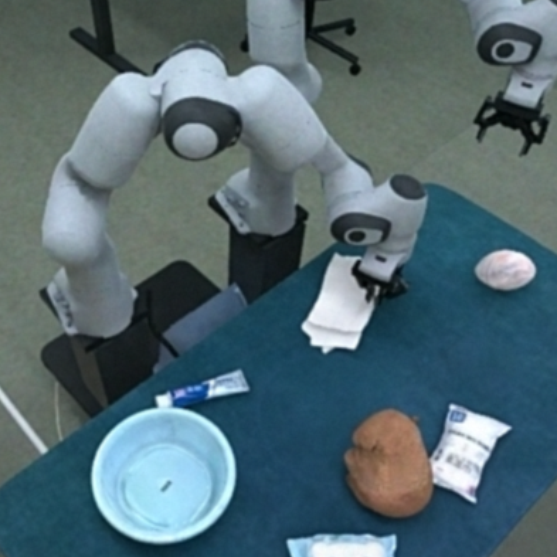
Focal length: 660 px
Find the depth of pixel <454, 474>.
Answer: About 1.3 meters.
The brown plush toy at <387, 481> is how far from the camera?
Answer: About 1.2 meters.
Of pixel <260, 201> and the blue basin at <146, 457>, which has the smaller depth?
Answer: The blue basin at <146, 457>.
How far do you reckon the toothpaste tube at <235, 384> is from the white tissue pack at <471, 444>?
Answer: About 0.5 meters.
